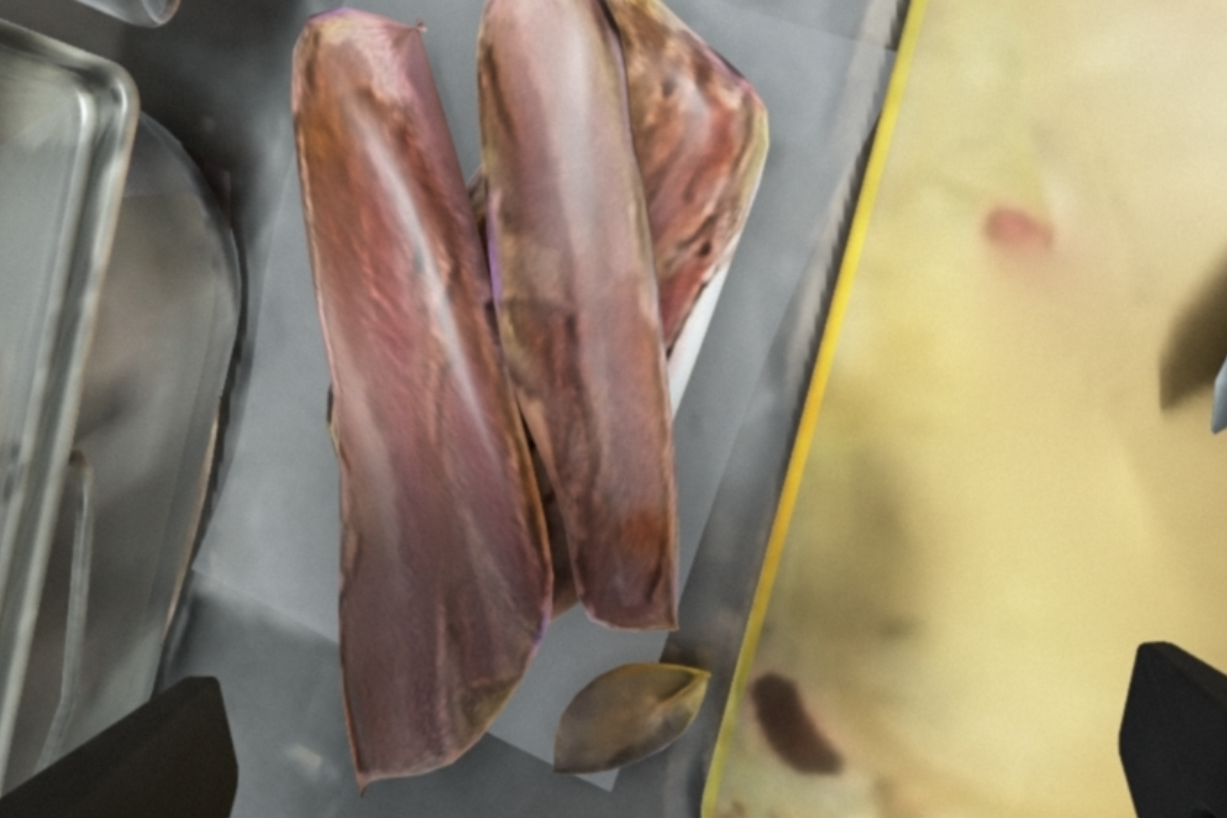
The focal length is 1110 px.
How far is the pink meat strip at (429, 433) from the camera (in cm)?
24.9
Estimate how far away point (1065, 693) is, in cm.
24.0
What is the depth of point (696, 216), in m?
0.243
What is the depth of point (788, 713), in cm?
25.8
